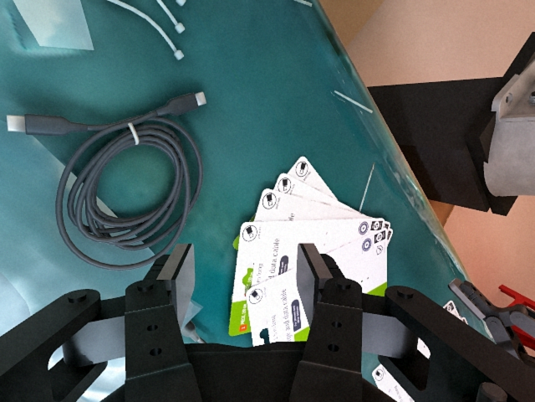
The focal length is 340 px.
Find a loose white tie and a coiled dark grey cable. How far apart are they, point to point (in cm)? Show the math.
Loose white tie: at (180, 55), depth ≈ 22.4 cm
Coiled dark grey cable: at (155, 136), depth ≈ 22.0 cm
Difference in the image plane ≈ 5.6 cm
Depth difference = 22.4 − 22.0 = 0.4 cm
Total distance = √(difference in the image plane² + depth difference²) = √(5.6² + 0.4²) = 5.6 cm
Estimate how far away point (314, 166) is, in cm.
31.5
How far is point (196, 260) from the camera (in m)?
0.268
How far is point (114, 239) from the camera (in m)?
0.221
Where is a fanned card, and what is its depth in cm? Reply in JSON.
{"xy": [256, 241], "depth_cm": 28.5}
